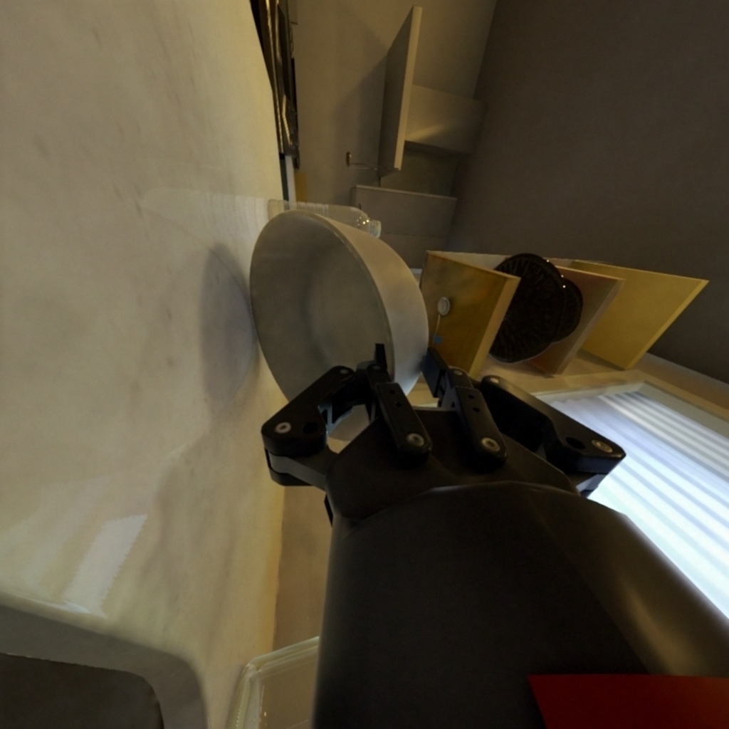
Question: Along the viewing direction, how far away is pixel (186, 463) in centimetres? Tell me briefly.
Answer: 9.8 centimetres.

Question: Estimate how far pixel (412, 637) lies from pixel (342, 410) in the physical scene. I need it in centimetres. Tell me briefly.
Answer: Roughly 9.8 centimetres in a straight line.

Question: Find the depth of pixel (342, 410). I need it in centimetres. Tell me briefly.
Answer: Roughly 12.4 centimetres.

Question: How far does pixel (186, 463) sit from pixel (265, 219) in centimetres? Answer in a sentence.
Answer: The distance is about 36.5 centimetres.

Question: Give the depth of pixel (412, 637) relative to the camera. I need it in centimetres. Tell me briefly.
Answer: 2.8 centimetres.

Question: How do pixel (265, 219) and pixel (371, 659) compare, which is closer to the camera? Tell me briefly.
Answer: Pixel (371, 659), I think.

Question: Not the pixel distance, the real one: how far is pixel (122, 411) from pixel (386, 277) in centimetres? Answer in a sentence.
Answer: They're about 11.8 centimetres apart.

